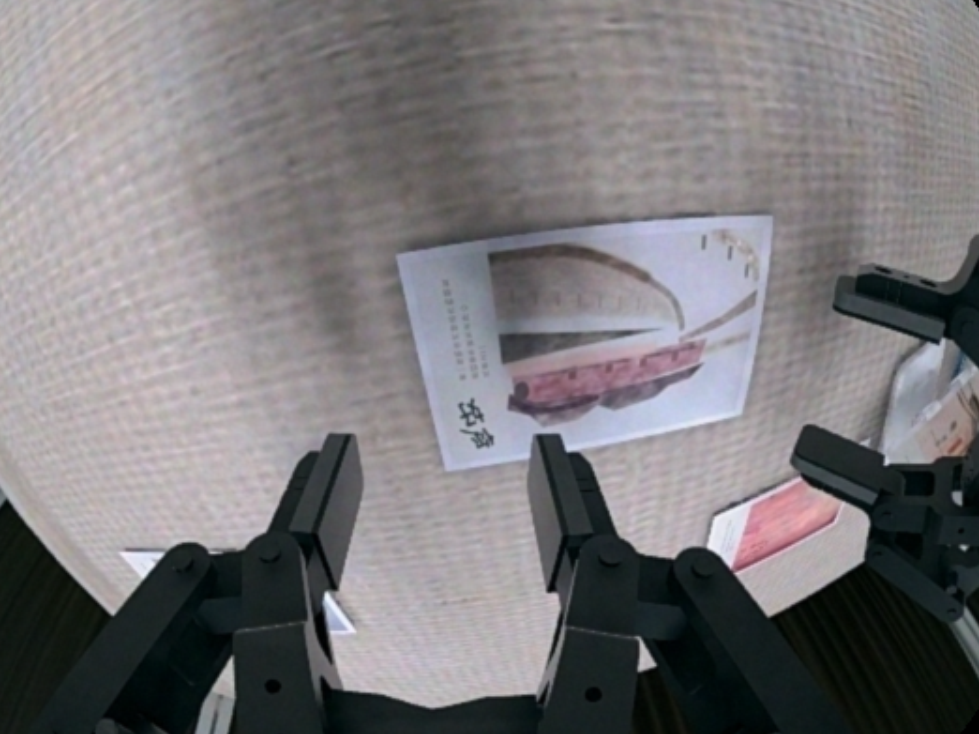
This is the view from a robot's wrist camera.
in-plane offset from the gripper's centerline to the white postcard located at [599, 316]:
Right by 5.3 centimeters and up by 2.5 centimeters.
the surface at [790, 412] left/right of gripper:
Right.
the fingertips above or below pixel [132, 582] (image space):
Above.
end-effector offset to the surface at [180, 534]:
Left by 15.0 centimeters, down by 9.6 centimeters and forward by 4.0 centimeters.
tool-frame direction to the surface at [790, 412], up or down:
Down.
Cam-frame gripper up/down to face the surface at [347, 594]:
Down.
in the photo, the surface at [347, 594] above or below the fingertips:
Below.
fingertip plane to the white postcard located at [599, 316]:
4.8 centimeters.
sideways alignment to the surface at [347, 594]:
Left by 5.9 centimeters.
